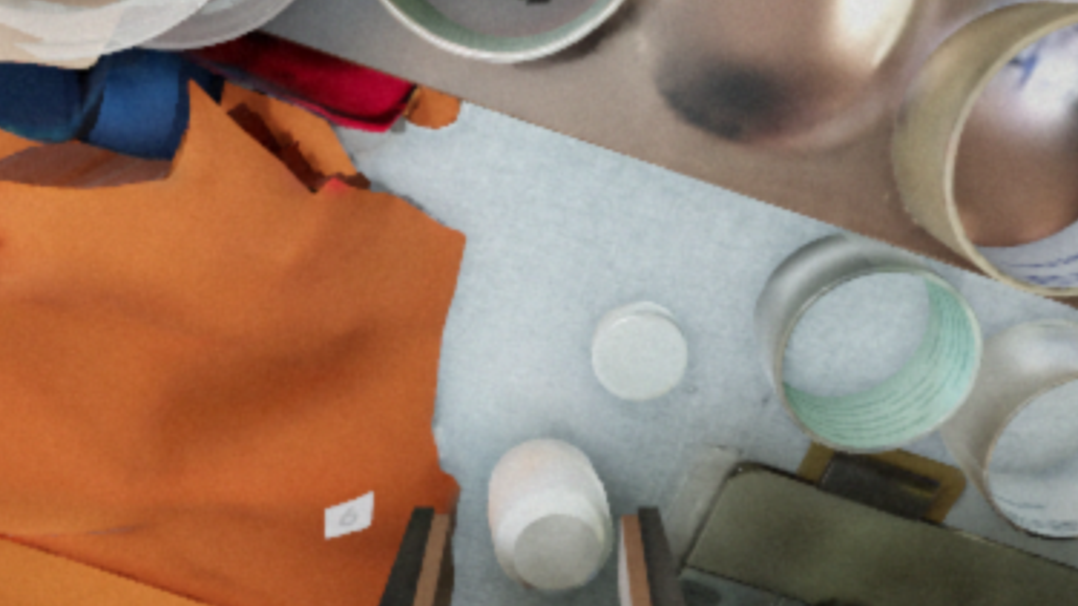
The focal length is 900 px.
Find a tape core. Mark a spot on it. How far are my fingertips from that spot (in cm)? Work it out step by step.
Where the fingertips would meet: at (536, 548), depth ≈ 16.4 cm
Tape core: at (901, 409), depth ≈ 38.6 cm
Ahead = object depth − fingertip depth = 38.6 − 16.4 = 22.2 cm
Right of the fingertips ≈ 15.1 cm
Down from the fingertips ≈ -1.1 cm
Distance = √(ahead² + right² + down²) = √(22.2² + 15.1² + (-1.1)²) = 26.9 cm
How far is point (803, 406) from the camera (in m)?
0.392
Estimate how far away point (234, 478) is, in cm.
40.3
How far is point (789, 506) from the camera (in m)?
0.437
